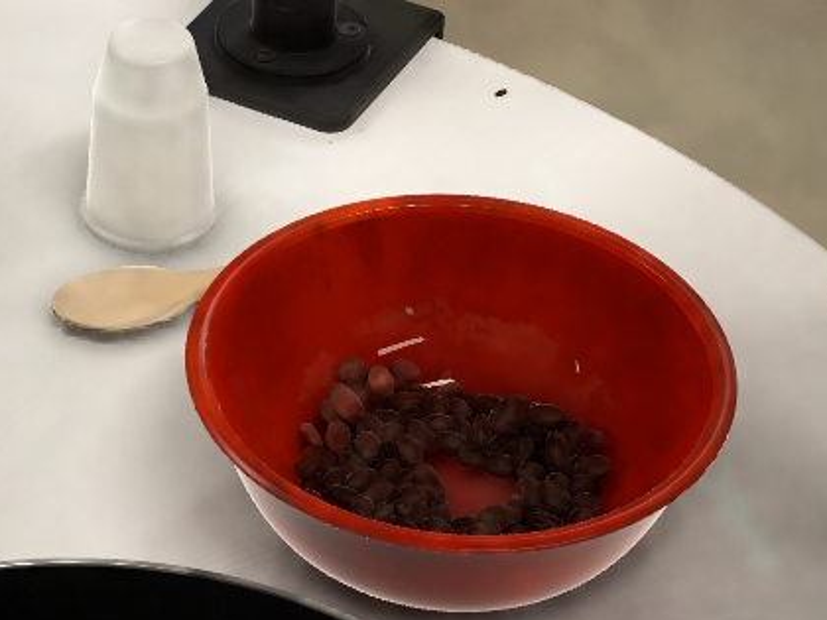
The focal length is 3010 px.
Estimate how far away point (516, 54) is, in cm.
239.4
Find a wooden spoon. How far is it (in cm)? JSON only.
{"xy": [128, 308], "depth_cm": 97.9}
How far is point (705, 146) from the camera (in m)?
2.314
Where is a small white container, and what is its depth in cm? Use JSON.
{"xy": [166, 176], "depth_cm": 98.9}
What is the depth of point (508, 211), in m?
0.941
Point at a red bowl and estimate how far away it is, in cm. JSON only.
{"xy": [526, 294], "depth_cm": 94.9}
